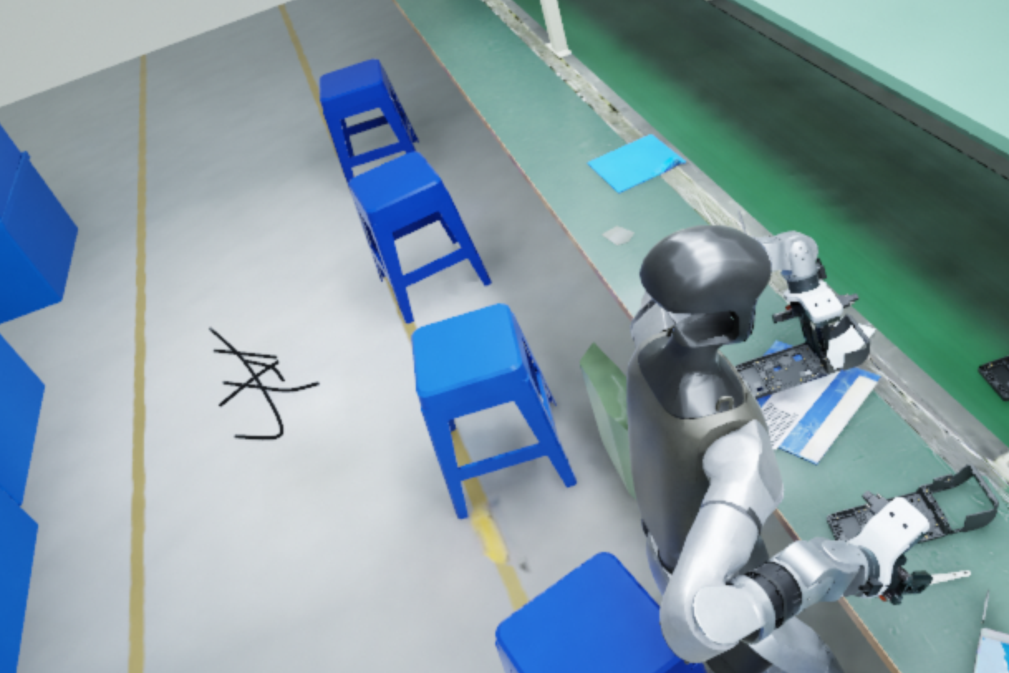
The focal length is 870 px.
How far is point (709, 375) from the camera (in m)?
1.02
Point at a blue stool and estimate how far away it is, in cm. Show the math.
Pixel: (476, 340)
Endpoints: (460, 315), (506, 467)
Size in pixels = sqrt((506 - 460)^2 + (467 - 315)^2) = 159 px
Physical size ≈ 41.7 cm
Distance = focal length * physical size / size in pixels = 870 * 41.7 / 159 = 228.2 cm
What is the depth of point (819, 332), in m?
1.40
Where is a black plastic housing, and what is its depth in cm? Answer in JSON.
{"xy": [753, 373], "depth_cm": 144.0}
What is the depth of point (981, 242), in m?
1.61
